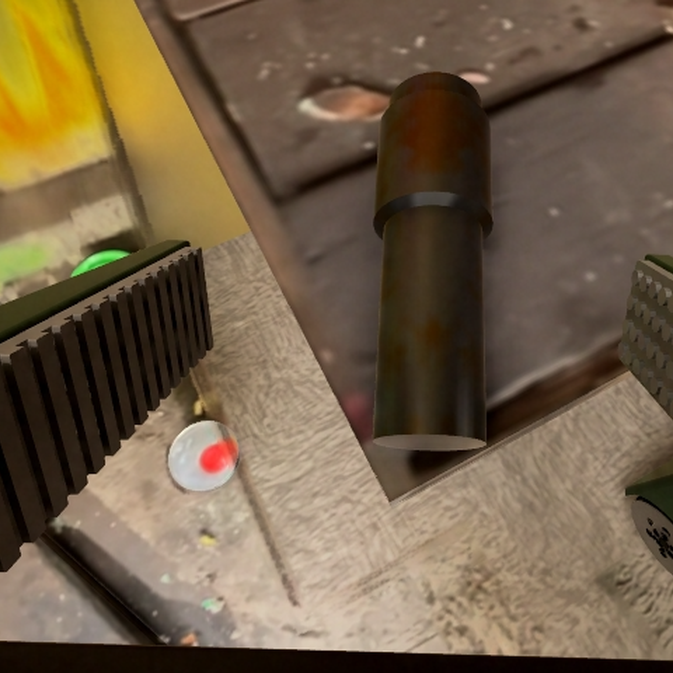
the spot at (440, 76) distance from fingertips (inches): 3
the spot at (412, 237) z distance from camera (inches): 5
the spot at (377, 206) forward offset from the jaw tips along the gripper's axis (inches): 1
